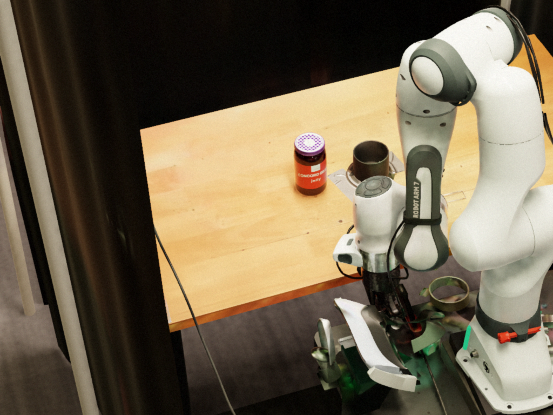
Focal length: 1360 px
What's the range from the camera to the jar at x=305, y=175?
~296 cm

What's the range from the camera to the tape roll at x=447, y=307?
~277 cm

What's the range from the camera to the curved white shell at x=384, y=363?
~249 cm

